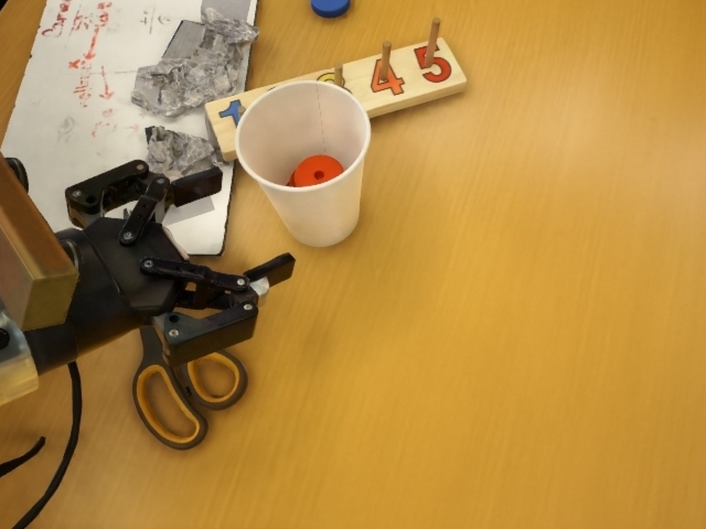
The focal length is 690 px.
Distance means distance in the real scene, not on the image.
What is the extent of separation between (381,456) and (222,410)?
0.117 meters

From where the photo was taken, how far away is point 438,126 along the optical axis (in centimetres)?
58.3

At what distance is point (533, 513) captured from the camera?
1.468ft

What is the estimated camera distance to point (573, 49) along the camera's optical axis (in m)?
0.607

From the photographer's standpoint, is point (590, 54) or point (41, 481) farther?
point (590, 54)

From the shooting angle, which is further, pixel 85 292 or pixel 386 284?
pixel 386 284

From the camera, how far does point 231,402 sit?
1.590ft

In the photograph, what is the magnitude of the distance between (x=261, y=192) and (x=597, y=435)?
1.032ft

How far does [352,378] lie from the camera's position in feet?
1.624

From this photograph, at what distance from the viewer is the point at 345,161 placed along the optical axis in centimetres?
53.1

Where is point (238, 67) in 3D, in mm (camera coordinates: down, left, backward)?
(-170, 98, -600)

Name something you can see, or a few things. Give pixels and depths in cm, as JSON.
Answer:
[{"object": "large grey crumpled tape", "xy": [204, 82], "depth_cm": 59.4}, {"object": "white cup", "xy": [309, 108], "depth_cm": 49.5}]

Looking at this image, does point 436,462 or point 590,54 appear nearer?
point 436,462

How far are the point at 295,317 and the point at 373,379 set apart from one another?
7.6cm

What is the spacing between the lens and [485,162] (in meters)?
0.564

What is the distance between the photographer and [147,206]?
1.504 feet

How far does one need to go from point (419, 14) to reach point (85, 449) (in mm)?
461

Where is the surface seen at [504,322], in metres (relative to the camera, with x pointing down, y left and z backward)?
(0.043, -0.111, -0.504)
